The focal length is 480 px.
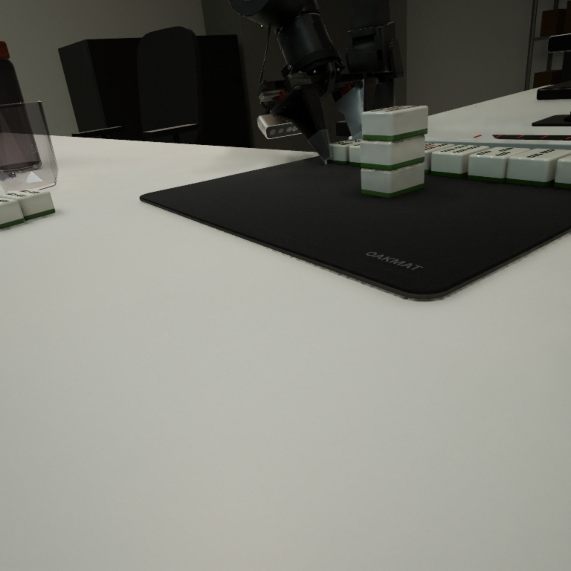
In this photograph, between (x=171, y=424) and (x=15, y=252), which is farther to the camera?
(x=15, y=252)

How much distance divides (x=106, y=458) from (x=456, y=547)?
10.1 centimetres

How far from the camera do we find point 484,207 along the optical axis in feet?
1.108

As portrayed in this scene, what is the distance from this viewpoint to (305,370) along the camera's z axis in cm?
18.0

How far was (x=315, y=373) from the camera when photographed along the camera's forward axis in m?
0.178

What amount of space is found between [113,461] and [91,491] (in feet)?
0.037

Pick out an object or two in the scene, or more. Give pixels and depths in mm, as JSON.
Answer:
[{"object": "black desk mat", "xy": [308, 195], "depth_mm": 422}, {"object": "laptop", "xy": [558, 88], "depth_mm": 935}]

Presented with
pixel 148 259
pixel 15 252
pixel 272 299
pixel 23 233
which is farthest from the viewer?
pixel 23 233

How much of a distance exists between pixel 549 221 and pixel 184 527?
0.278 m

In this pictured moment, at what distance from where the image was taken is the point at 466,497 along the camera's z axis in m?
0.121

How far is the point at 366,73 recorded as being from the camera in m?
0.600

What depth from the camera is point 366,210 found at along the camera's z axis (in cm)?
35.8

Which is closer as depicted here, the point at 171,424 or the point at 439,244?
the point at 171,424

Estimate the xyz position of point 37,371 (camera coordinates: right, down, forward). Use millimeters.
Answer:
(-103, 36, 198)

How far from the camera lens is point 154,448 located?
0.149 meters

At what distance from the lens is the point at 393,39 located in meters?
0.778

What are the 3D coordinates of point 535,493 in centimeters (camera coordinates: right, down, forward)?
(6.3, 5.2, 12.0)

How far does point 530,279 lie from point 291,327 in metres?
0.121
